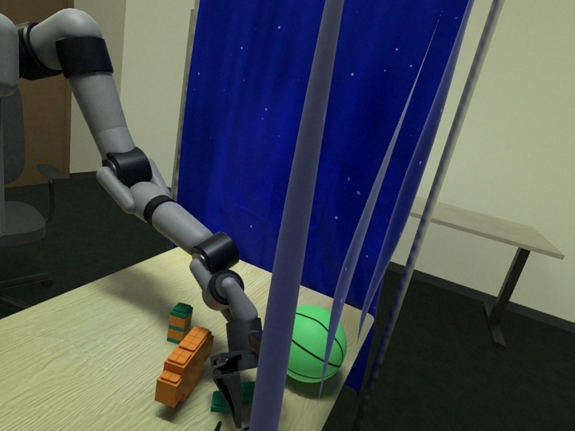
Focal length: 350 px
Looking at the spot at (x=415, y=241) and the spot at (x=89, y=321), what sits nearer the lens is the spot at (x=89, y=321).
Seen from the camera, the spot at (x=332, y=397) lies at a depth of 0.630 m.
Checking the spot at (x=125, y=394) against the spot at (x=149, y=179), the one with less depth is the spot at (x=125, y=394).
Of the pair the spot at (x=428, y=203) and the spot at (x=168, y=406), the one farther out is the spot at (x=428, y=203).
The direct distance between the spot at (x=149, y=179) and the spot at (x=125, y=394) works out to 0.389 m.
